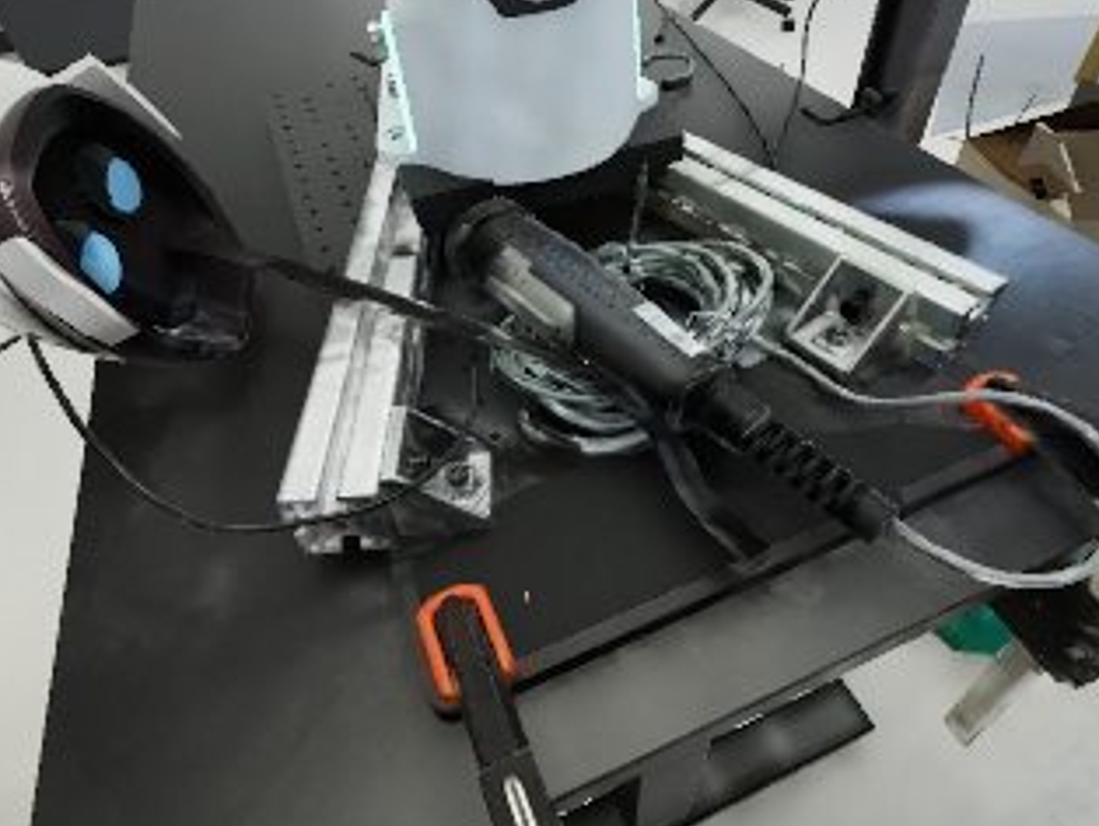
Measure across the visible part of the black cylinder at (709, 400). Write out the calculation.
Real size ≈ 24.5 cm
Opposite edges: (458, 217), (884, 527)
Size in the image = √((884 - 458)² + (527 - 217)²) = 527 px
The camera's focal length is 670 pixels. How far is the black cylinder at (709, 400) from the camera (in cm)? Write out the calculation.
Depth = focal length × real size / size in the image = 670 × 24.5 / 527 = 31.1 cm
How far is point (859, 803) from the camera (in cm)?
81.2
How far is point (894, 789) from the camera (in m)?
0.820
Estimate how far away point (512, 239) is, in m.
0.347
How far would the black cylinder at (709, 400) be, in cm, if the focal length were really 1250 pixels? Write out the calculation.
Depth = focal length × real size / size in the image = 1250 × 24.5 / 527 = 58.1 cm
